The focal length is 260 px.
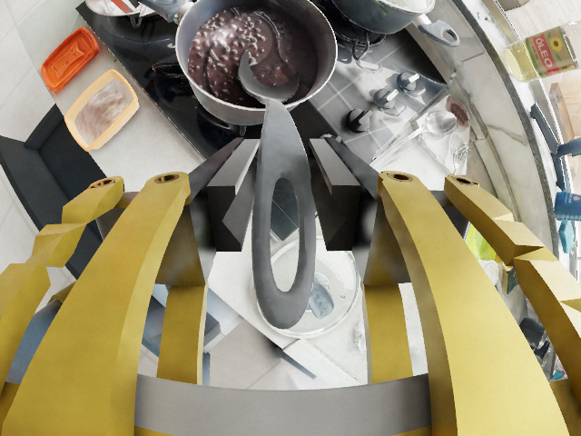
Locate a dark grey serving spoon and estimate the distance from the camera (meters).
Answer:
[294,167], 0.119 meters

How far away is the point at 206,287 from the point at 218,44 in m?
0.28

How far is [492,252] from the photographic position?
1.549ft

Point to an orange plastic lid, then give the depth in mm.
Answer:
(57, 63), 247 mm

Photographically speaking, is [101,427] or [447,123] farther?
[447,123]

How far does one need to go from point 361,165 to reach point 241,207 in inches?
1.62

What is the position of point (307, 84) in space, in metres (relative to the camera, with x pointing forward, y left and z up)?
(0.267, -0.019, 0.152)

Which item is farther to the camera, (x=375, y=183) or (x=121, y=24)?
(x=121, y=24)

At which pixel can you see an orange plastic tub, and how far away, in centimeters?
(89,126), 27.5 centimeters

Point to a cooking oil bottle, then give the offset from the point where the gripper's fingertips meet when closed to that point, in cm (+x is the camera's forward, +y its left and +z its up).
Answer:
[526,57], offset (11.9, -40.2, 24.2)

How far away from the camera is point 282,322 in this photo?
0.277 feet

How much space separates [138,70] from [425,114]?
1.607 ft

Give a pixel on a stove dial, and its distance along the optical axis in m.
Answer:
(405, 84), 0.385 m

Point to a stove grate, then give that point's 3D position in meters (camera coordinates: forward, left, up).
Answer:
(366, 48), at (0.326, -0.116, 0.259)

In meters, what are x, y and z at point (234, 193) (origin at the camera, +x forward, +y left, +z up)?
(0.064, 0.014, 0.006)

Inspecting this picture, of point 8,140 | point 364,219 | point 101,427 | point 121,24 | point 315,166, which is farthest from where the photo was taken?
point 8,140

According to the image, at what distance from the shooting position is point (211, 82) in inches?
9.42

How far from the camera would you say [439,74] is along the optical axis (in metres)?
0.43

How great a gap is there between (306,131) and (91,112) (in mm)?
325

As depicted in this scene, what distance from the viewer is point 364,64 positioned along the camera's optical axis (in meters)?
0.38

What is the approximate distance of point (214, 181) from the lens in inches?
2.63

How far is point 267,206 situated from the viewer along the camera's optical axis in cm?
10.1

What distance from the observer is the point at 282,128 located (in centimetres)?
13.9
